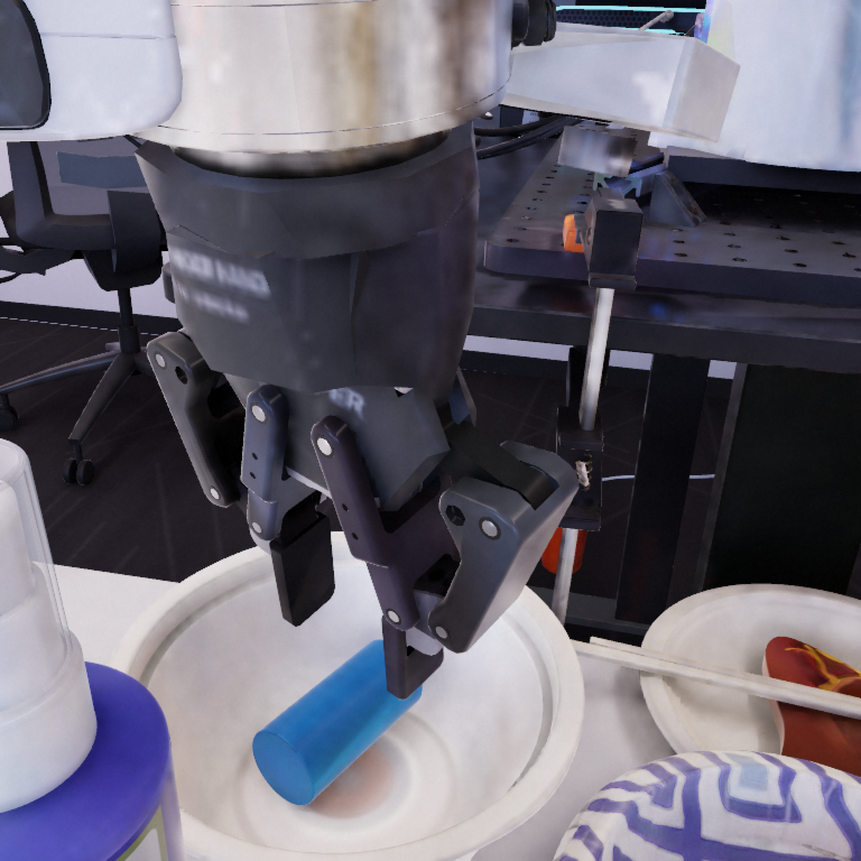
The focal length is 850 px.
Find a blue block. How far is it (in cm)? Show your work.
Position in the image: (298, 749)
Edge pixels: (307, 691), (362, 753)
Size in the image = sqrt((362 - 307)**2 + (753 - 691)**2) = 83 px
Physical size ~ 2.9 cm
Depth = focal length * physical size / size in the image = 850 * 2.9 / 83 = 29.7 cm
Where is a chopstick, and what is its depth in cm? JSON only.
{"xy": [580, 647], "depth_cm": 34.5}
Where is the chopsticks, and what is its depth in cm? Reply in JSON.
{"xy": [693, 663], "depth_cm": 33.8}
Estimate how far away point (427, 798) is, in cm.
29.4
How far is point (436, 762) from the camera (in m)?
0.309
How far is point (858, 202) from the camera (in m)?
0.509
